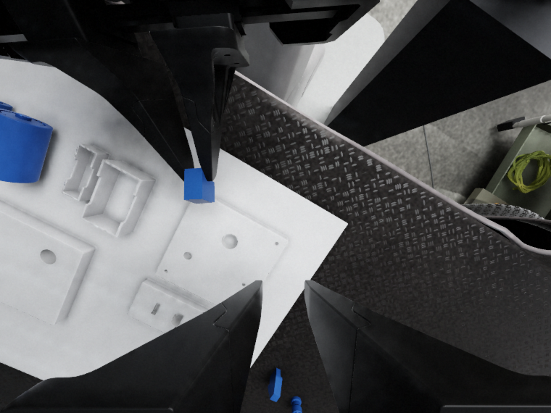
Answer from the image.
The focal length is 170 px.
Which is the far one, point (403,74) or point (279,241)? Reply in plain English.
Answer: That would be point (403,74).
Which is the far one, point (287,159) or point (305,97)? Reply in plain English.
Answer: That would be point (305,97).
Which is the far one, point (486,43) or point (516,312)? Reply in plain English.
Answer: That would be point (516,312).
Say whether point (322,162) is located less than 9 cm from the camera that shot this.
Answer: no
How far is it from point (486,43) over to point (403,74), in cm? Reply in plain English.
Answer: My estimate is 8.8 cm.
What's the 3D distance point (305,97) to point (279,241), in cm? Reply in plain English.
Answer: Approximately 70.4 cm.
